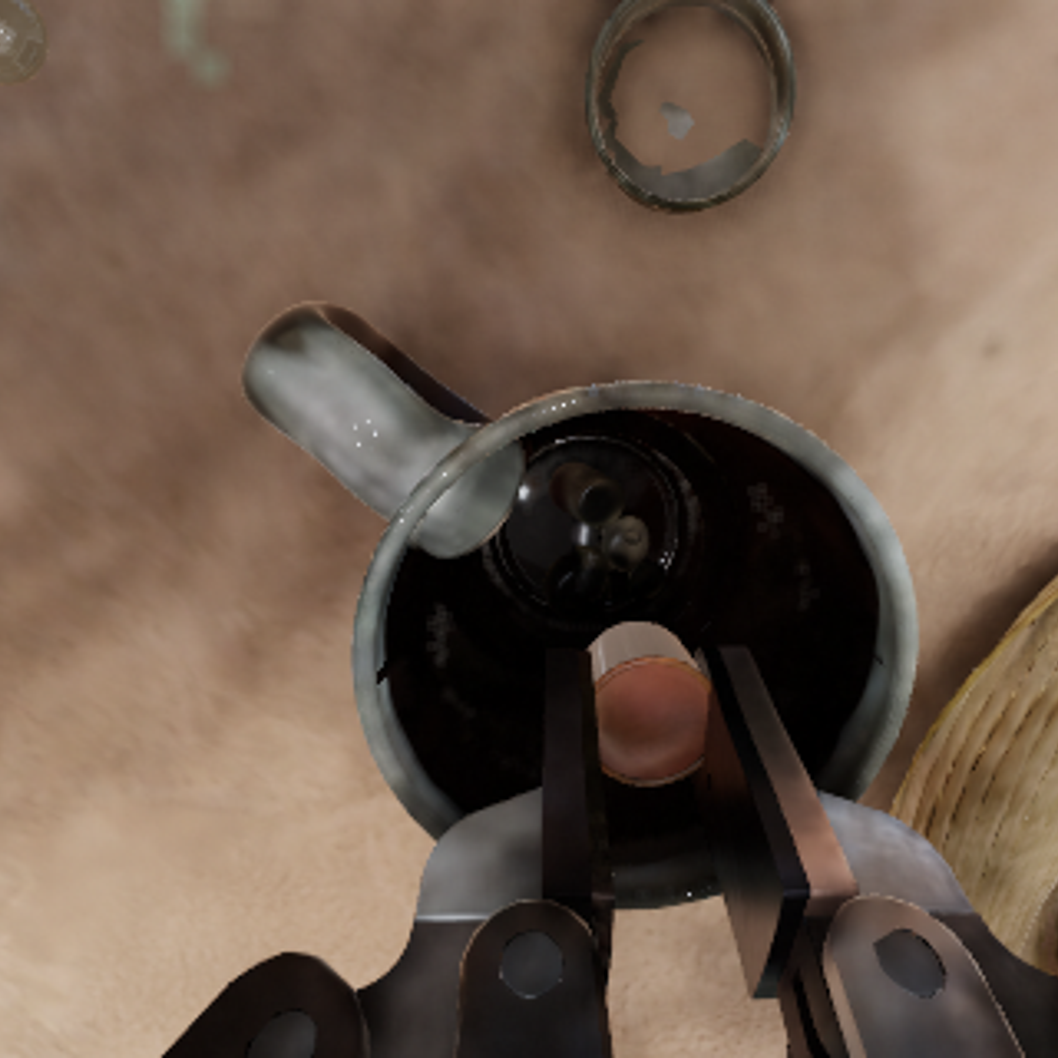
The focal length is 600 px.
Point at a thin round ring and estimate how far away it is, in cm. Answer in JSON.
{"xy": [722, 176], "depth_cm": 14.3}
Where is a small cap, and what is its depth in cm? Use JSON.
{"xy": [639, 676], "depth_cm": 8.3}
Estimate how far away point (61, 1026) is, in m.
0.202
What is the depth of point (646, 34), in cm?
13.6
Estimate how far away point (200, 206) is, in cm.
14.1
